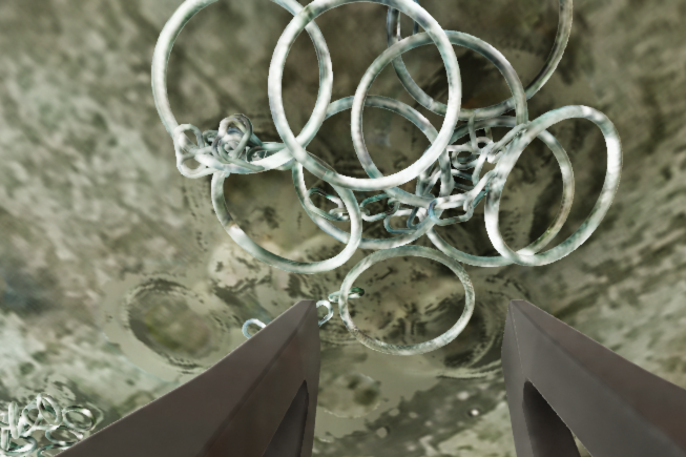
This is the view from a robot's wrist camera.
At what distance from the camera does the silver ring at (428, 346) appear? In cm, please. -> 10.0 centimeters.
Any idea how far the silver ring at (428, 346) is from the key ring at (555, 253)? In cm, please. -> 3.4 centimeters.
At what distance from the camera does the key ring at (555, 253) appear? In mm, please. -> 82 millimeters.
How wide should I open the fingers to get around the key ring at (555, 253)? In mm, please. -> 26 millimeters.
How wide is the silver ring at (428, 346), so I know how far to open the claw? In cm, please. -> 2.7 centimeters.
